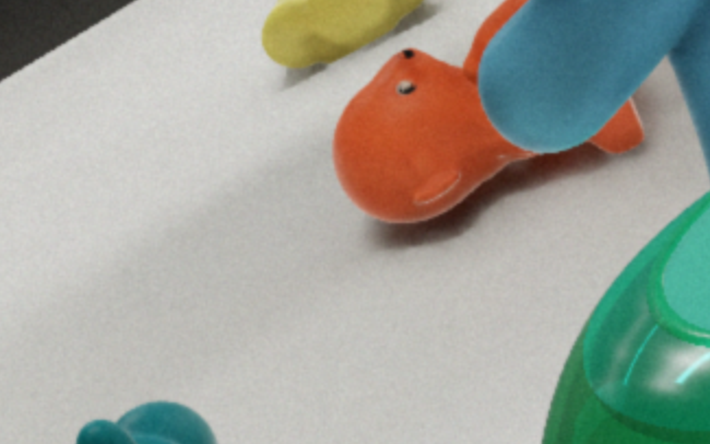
In the real scene, the spot at pixel [689, 82] and the spot at pixel [103, 425] are separated by 147 millimeters, point to point.
The depth of the spot at pixel [697, 154] is 570 millimeters.
From the viewpoint of this photo, the spot at pixel [608, 270] is 530 millimeters away.
Ranking the spot at pixel [689, 82] and the spot at pixel [138, 324] by depth, the farther comes out as the spot at pixel [138, 324].
The camera is separated from the spot at pixel [204, 388] by 587 millimeters.
Looking through the camera, the spot at pixel [455, 235] is about 601 millimeters away.
